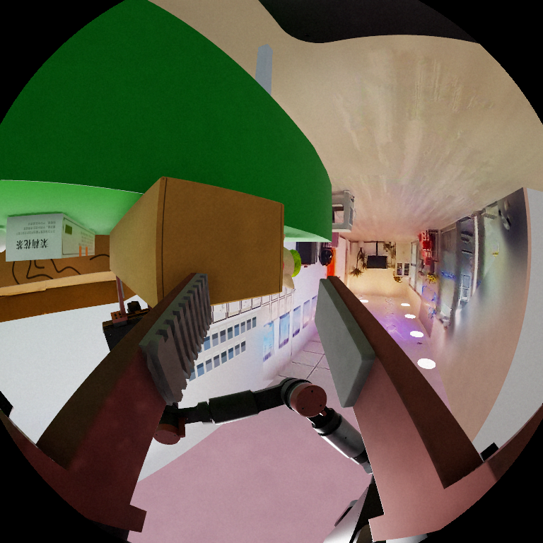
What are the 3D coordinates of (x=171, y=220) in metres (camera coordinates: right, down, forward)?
(-0.041, -0.020, 0.078)

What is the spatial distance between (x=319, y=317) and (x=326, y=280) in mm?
13

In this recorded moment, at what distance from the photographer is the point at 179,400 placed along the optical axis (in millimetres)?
42

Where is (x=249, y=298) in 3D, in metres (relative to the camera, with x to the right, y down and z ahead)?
(-0.012, 0.014, 0.114)

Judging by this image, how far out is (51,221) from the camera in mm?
94

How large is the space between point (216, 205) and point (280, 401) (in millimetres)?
432

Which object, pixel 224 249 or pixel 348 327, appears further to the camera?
pixel 224 249

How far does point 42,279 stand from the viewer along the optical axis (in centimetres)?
17.5

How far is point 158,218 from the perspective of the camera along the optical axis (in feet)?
0.242

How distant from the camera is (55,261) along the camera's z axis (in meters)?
0.200

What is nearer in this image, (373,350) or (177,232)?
(373,350)

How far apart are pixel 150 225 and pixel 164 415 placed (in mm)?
407

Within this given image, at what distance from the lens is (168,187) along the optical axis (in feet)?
0.246

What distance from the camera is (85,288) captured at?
467 mm

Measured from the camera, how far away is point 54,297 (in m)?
0.367

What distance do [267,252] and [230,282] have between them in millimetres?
30

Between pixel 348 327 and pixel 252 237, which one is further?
pixel 252 237
